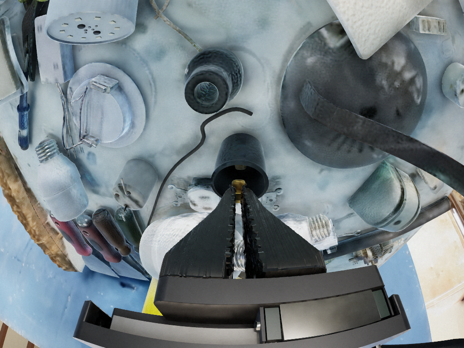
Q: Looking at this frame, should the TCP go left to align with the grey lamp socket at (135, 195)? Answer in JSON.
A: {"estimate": true}
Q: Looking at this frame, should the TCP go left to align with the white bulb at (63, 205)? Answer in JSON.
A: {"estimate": true}
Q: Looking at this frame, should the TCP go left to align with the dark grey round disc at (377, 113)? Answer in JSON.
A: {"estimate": false}
